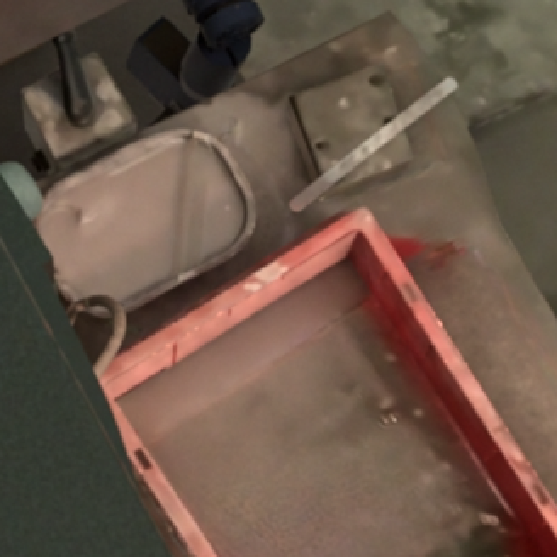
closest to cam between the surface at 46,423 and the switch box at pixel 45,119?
That's the surface at 46,423.
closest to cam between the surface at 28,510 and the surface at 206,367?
That's the surface at 28,510.
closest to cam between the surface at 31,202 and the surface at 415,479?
That's the surface at 31,202.
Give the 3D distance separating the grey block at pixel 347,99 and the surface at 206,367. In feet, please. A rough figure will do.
Around 1 ft.
